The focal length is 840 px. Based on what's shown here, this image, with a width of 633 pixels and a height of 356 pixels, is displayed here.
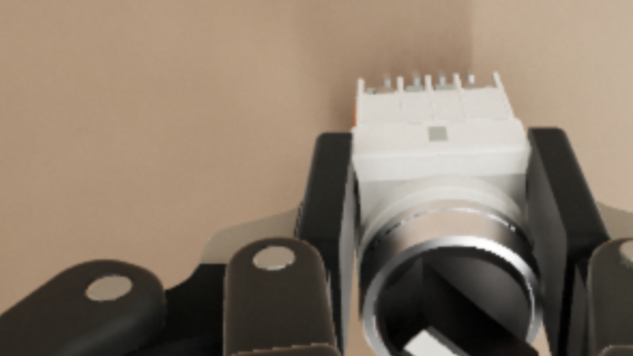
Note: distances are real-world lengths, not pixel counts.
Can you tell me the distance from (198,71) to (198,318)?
102 millimetres

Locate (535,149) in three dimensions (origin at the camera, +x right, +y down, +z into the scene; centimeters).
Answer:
(3.5, -0.5, 13.3)

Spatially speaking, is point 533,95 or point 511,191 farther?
point 533,95

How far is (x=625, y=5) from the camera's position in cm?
17.5

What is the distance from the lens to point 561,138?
0.133 m

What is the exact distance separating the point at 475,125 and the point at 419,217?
2.7 cm

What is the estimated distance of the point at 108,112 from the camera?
0.203 m

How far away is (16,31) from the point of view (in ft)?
0.641

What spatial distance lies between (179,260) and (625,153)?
0.377 ft

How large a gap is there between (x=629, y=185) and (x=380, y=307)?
3.88 inches

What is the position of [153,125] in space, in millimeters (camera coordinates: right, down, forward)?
(-38, -13, 203)

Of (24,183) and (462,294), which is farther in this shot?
(24,183)

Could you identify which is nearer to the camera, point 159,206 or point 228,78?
point 228,78

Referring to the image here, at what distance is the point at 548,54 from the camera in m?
0.182

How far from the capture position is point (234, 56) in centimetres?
19.2

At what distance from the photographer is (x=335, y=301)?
11.4 centimetres

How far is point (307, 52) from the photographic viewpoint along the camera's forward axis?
189 mm
